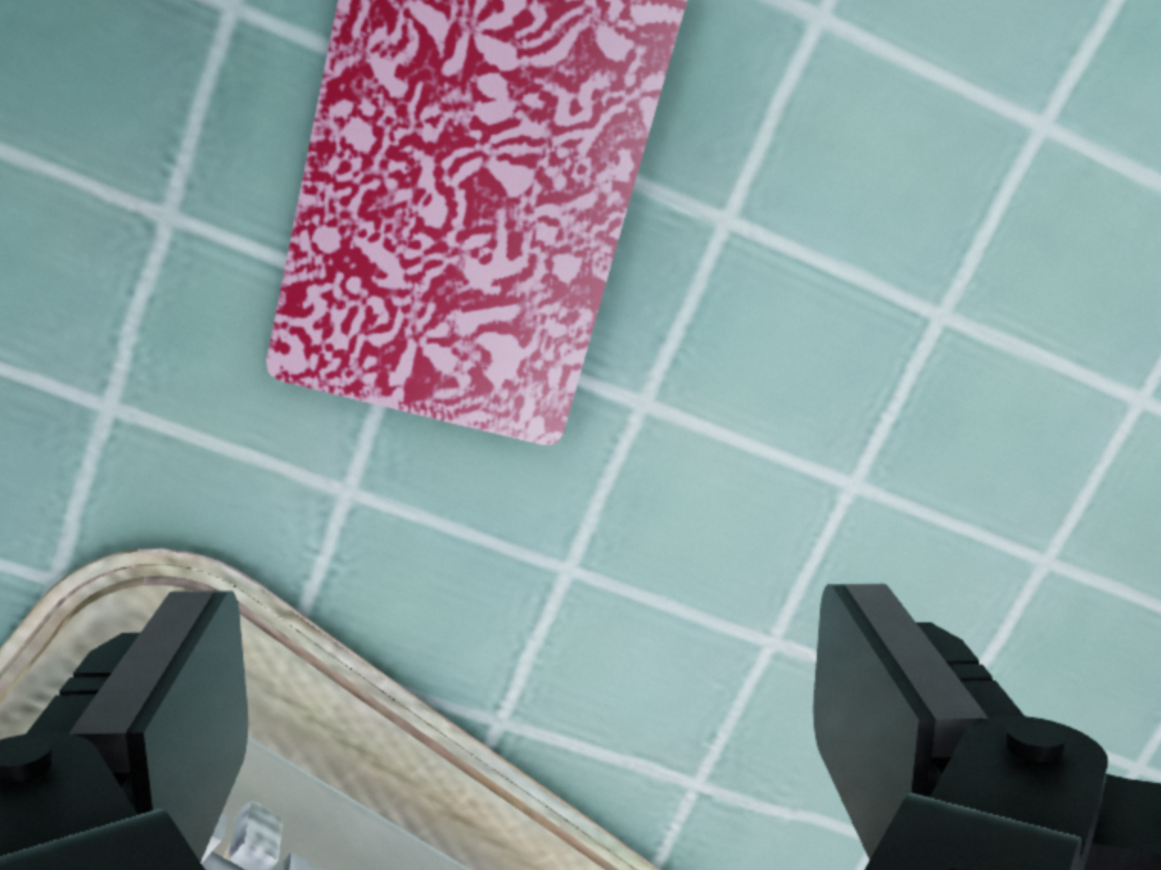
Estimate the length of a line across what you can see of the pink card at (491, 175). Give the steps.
Physical size: about 5.7 cm
Edge pixels: (312, 132), (627, 208)
Size in the image = sqrt((627 - 312)^2 + (208 - 132)^2) = 324 px
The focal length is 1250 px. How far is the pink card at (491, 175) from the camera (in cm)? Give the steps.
Distance from the camera = focal length * physical size / size in the image = 1250 * 5.7 / 324 = 22.0 cm
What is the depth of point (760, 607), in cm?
26.5
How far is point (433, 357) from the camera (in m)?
0.234
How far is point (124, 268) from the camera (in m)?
0.228
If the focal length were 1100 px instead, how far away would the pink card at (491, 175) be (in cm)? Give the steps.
Distance from the camera = focal length * physical size / size in the image = 1100 * 5.7 / 324 = 19.4 cm
